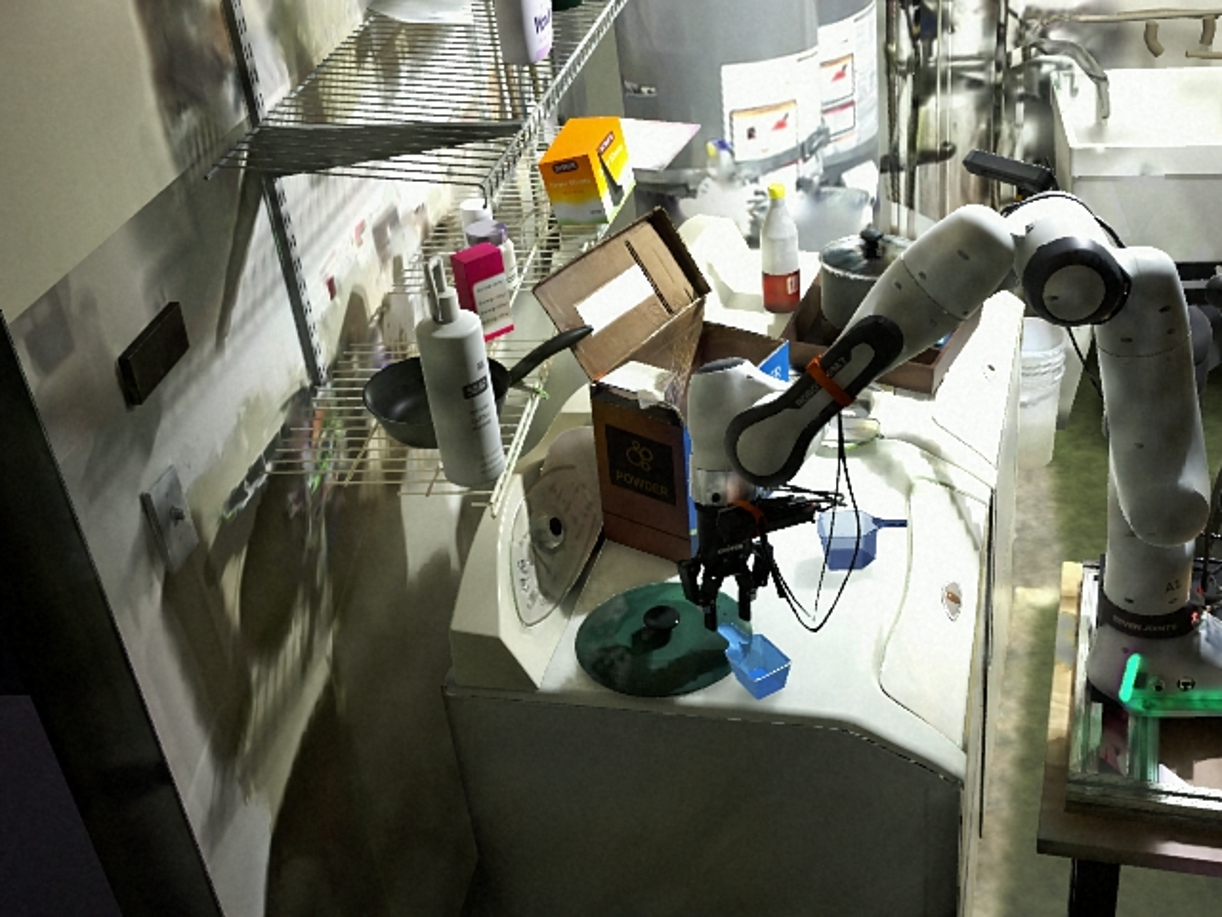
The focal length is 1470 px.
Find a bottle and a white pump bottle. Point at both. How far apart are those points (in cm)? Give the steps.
Bottle: pixel (781, 268), depth ≈ 278.0 cm
White pump bottle: pixel (438, 342), depth ≈ 172.8 cm
Difference in the image plane ≈ 49.1 cm
Depth difference = 278.0 − 172.8 = 105.2 cm
Straight-line distance = √(difference in the image plane² + depth difference²) = √(49.1² + 105.2²) = 116.1 cm
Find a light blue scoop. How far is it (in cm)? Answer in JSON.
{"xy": [774, 665], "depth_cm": 194.6}
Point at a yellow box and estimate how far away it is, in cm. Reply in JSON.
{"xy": [590, 148], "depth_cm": 240.1}
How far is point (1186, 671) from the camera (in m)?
1.954
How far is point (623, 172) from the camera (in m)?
2.518
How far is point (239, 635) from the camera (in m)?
1.858
